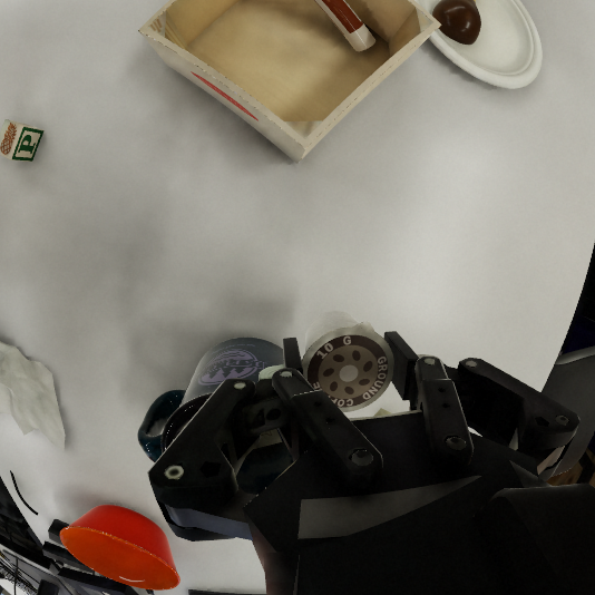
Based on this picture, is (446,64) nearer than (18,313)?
Yes

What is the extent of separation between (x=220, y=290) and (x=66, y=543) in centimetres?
42.5

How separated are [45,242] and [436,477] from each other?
1.017 ft

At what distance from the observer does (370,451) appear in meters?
0.069

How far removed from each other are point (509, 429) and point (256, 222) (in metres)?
0.202

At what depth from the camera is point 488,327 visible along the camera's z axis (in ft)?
0.872

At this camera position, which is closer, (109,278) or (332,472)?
(332,472)

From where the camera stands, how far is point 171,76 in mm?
186

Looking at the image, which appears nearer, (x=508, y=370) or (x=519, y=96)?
(x=519, y=96)

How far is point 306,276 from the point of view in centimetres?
24.0

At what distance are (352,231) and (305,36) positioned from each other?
6.27 inches

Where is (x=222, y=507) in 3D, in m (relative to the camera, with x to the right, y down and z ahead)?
(-0.020, 0.054, 0.067)

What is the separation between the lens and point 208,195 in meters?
0.217

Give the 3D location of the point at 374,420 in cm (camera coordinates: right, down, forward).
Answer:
(2.5, 3.9, 9.3)

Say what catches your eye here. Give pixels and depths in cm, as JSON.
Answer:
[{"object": "orange bowl", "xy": [104, 547], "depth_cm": 30.5}]

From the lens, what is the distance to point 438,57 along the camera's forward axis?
0.631ft

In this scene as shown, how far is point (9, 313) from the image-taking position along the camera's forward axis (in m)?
0.225

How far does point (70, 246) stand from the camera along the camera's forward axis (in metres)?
0.216
